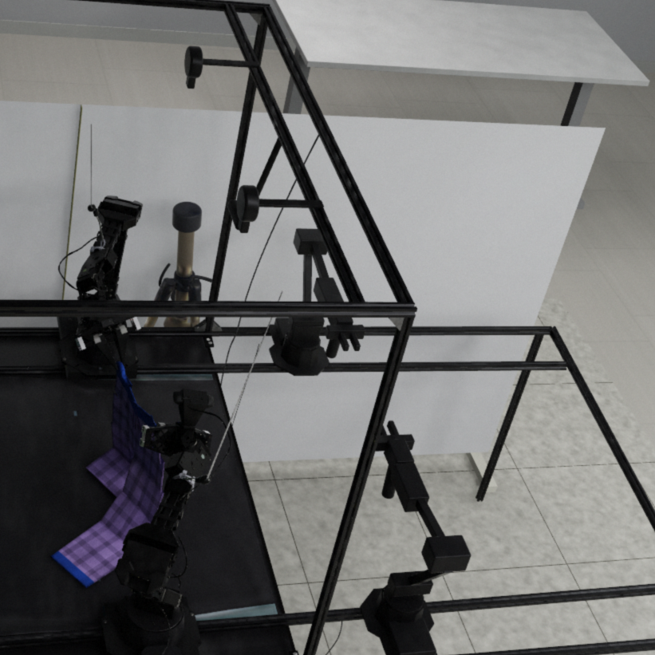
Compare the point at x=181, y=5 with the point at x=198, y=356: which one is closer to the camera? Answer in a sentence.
For the point at x=181, y=5 versus the point at x=198, y=356, closer to the camera is the point at x=181, y=5.

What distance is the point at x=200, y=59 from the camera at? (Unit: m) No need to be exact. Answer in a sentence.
From the viewpoint of this photo, the point at x=200, y=59 is 2.8 m away.

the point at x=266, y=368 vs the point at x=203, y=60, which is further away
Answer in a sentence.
Of the point at x=266, y=368 and the point at x=203, y=60, the camera is farther from the point at x=266, y=368.

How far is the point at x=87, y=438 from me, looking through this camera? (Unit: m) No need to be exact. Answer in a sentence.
Looking through the camera, the point at x=87, y=438 is about 3.4 m away.

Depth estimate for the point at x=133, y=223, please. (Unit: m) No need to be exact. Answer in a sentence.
Seen from the camera, the point at x=133, y=223 lies at a depth of 3.3 m.

